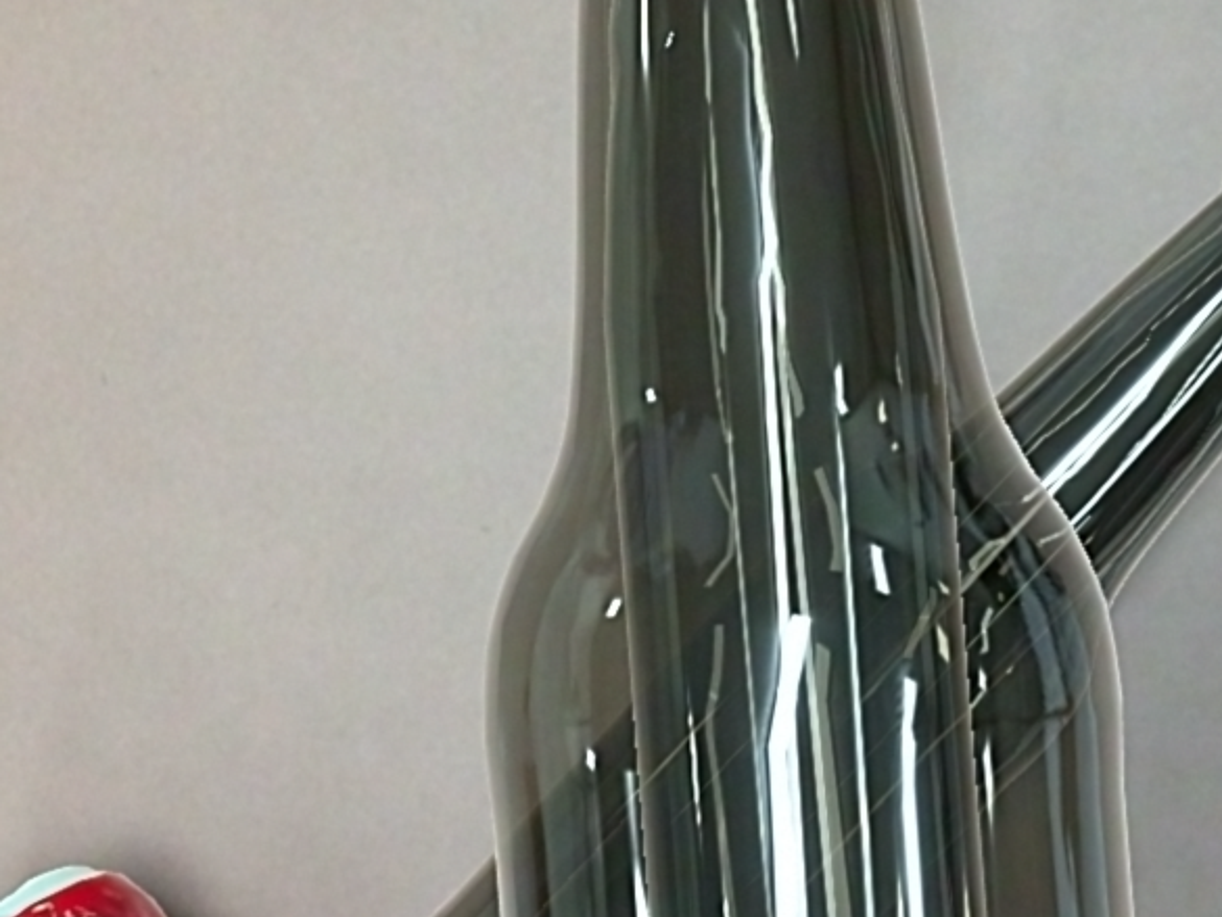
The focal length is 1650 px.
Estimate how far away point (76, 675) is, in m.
0.310
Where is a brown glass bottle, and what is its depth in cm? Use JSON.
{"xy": [734, 519], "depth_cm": 11.6}
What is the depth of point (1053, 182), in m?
0.276
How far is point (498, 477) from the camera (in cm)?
29.5
